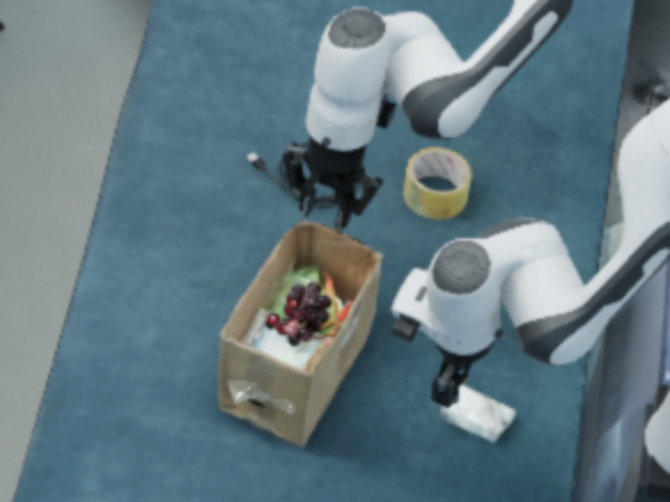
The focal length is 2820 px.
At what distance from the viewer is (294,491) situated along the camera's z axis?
12.078ft

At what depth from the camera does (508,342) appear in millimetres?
3879

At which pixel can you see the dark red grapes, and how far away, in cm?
[315,310], 371.5 cm

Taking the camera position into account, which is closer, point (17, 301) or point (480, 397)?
point (480, 397)

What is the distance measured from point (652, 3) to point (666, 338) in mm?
1581

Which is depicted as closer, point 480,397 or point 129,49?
point 480,397

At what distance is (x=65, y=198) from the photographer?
195.49 inches

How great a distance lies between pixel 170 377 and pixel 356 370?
25.2 cm

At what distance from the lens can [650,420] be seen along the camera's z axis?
3.781 m

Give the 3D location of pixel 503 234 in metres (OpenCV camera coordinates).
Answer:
(0.202, -0.019, 3.383)

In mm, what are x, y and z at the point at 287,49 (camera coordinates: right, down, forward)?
(-70, -301, 4204)

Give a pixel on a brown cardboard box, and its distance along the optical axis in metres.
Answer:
[363, 273], 3.795 metres

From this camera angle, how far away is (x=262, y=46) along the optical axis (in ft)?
13.785

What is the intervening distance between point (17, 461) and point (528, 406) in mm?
1108

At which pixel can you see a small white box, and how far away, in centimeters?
(489, 425), 375.2 centimeters

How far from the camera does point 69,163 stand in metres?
5.019

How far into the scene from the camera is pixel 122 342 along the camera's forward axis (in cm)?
381.4

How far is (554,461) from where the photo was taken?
3754 mm

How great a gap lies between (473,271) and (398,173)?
29.37 inches

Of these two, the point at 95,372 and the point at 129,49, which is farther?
the point at 129,49

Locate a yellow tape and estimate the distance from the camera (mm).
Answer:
(460, 170), 4032 mm
